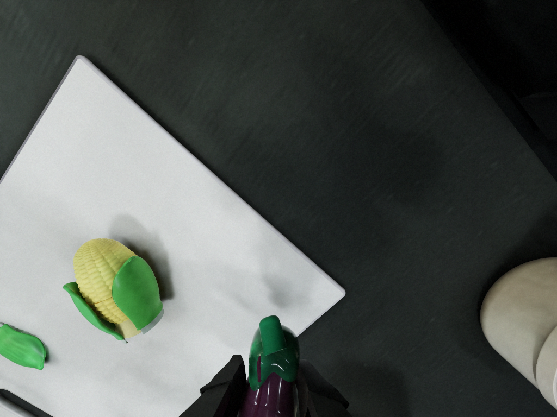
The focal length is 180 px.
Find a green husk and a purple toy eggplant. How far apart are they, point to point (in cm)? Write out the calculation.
Green husk: at (11, 343), depth ≈ 16.8 cm
Purple toy eggplant: at (280, 353), depth ≈ 9.6 cm
Gap in the image plane ≈ 24.9 cm
Depth gap = 16.8 - 9.6 = 7.2 cm
Straight-line distance = √(gap in the image plane² + depth gap²) = √(24.9² + 7.2²) = 25.9 cm
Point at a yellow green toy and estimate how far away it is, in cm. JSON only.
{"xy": [136, 292], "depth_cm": 13.3}
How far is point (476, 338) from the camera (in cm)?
18.4
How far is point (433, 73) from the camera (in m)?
0.14
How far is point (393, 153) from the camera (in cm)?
14.8
